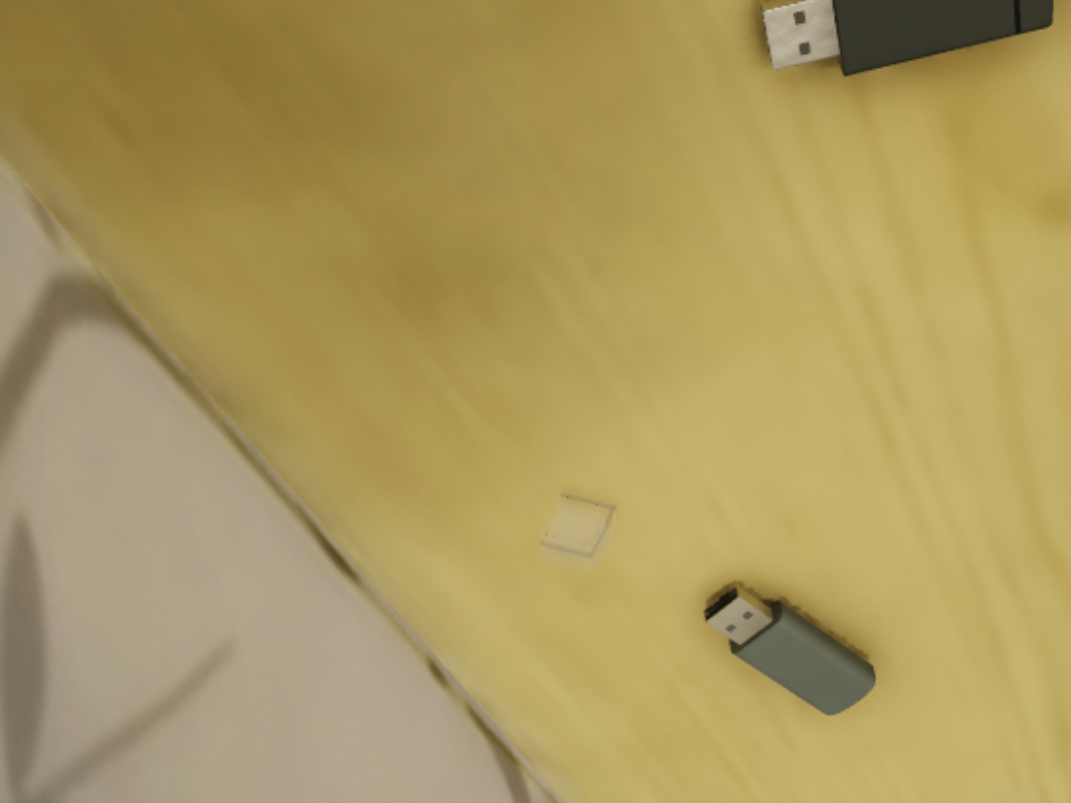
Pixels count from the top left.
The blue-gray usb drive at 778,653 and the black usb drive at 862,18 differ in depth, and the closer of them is the black usb drive.
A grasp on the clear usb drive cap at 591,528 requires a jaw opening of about 1.7 cm.
